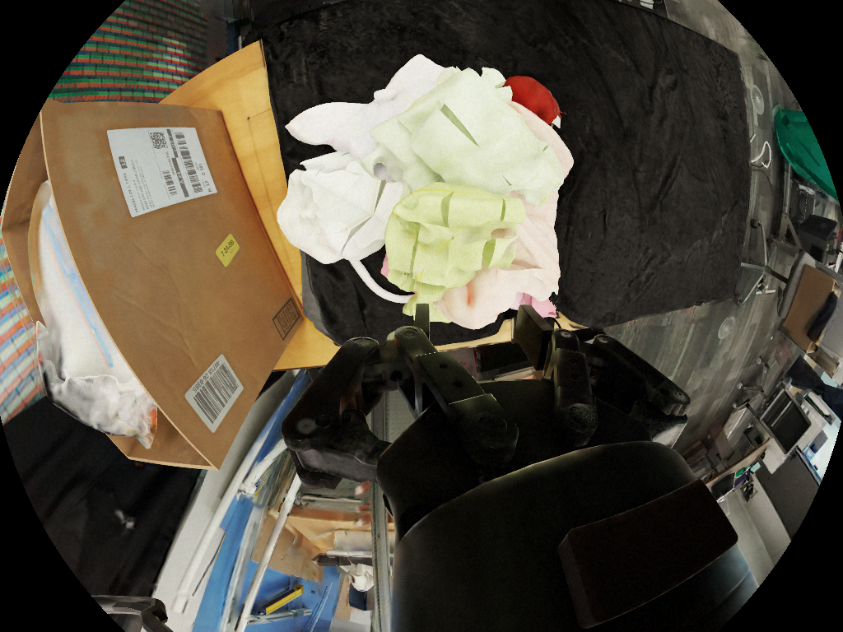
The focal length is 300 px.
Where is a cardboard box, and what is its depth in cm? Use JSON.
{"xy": [219, 287], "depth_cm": 29.9}
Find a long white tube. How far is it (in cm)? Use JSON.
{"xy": [270, 542], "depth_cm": 65.8}
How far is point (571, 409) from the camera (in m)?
0.073
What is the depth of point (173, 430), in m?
0.286
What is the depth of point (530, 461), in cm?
6.6
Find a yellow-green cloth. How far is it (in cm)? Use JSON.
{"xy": [427, 225], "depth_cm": 22.7}
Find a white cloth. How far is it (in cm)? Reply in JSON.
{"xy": [344, 200], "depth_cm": 31.4}
